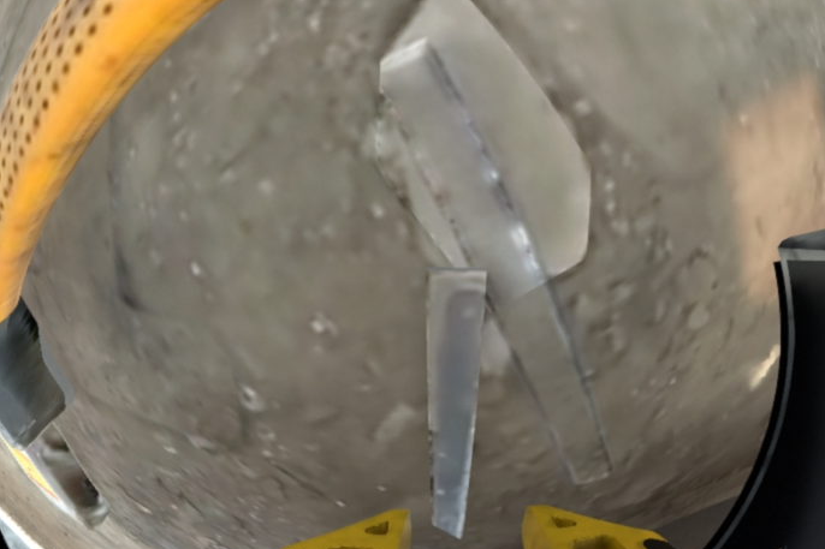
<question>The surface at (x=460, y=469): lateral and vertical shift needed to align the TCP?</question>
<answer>left: 0.2 cm / up: 1.2 cm</answer>
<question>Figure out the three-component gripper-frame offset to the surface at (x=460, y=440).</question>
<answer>left: 0.3 cm / up: 2.5 cm / forward: 0.8 cm</answer>
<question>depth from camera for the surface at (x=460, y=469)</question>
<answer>about 9.2 cm</answer>
